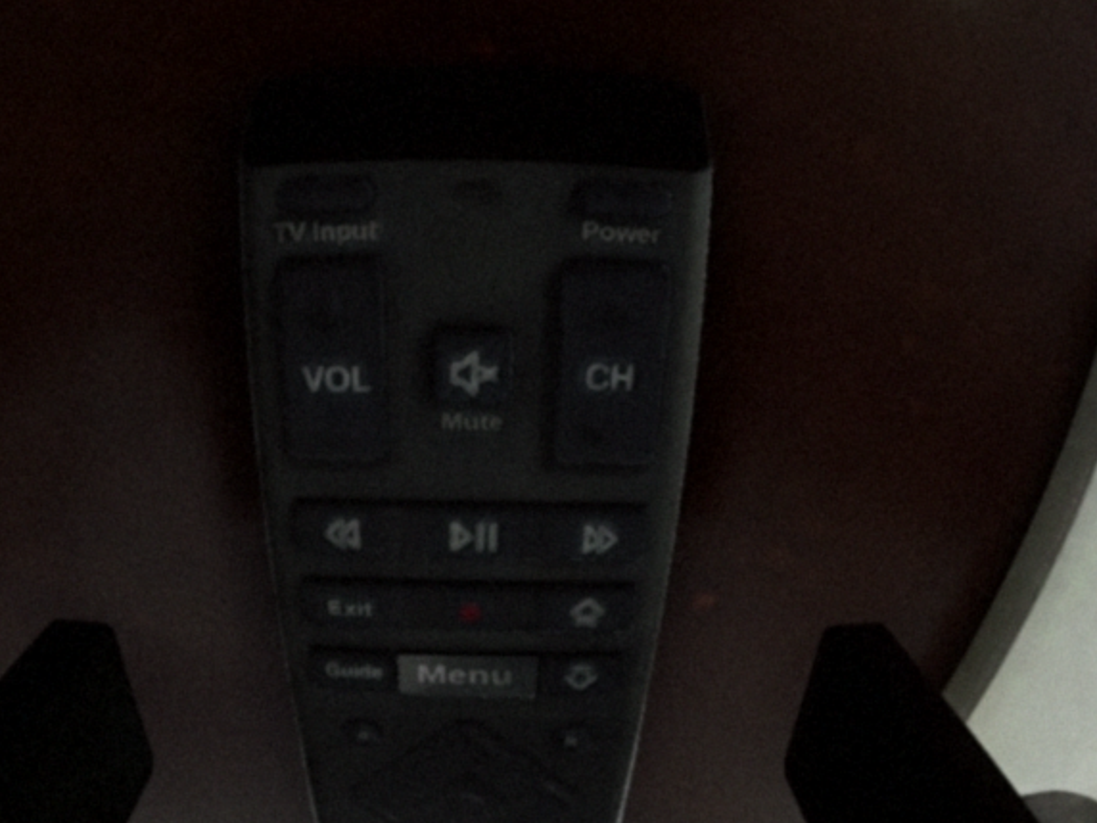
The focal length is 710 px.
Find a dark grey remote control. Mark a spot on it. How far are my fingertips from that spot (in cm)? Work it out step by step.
Where the fingertips would meet: pixel (464, 659), depth ≈ 7.8 cm
Dark grey remote control: pixel (553, 235), depth ≈ 5.8 cm
Forward = object depth - fingertip depth = 5.8 - 7.8 = -2.0 cm
Right of the fingertips ≈ 0.8 cm
Down from the fingertips ≈ -4.1 cm
Total distance = sqrt(forward^2 + right^2 + down^2) = sqrt((-2.0)^2 + 0.8^2 + (-4.1)^2) = 4.6 cm
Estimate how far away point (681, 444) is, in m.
0.07
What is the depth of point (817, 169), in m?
0.07
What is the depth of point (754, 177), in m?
0.07
